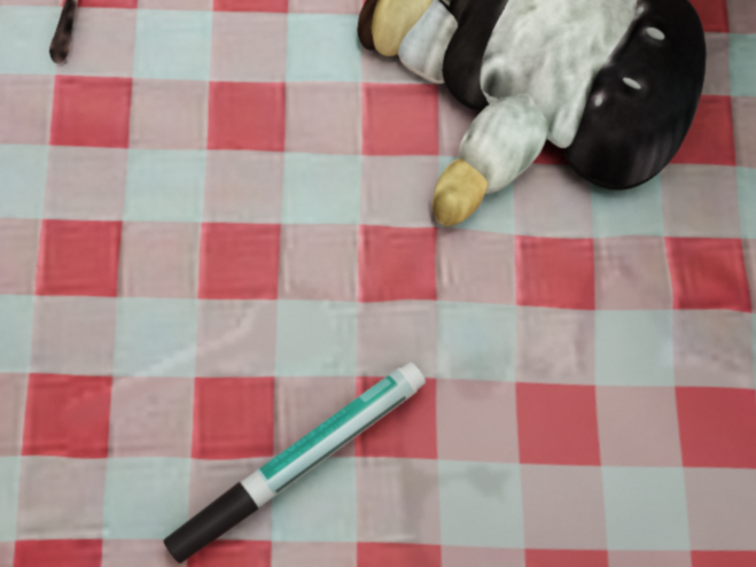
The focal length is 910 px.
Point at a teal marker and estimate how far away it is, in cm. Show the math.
Location: (356, 421)
Edge pixels: (248, 495), (419, 371)
Apparent span = √((419 − 248)² + (495 − 371)²) = 211 px
True span ≈ 10.1 cm
Distance from the camera = focal length × true span ÷ apparent span = 910 × 10.1 ÷ 211 = 43.6 cm
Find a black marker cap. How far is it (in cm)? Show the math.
Location: (182, 540)
Edge pixels: (169, 552), (248, 495)
Apparent span = √((248 − 169)² + (552 − 495)²) = 97 px
True span ≈ 4.4 cm
Distance from the camera = focal length × true span ÷ apparent span = 910 × 4.4 ÷ 97 = 41.3 cm
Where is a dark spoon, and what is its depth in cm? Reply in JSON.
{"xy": [56, 47], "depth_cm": 48.4}
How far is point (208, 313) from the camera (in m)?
0.459
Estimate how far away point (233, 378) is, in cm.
45.2
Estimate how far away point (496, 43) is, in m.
0.460
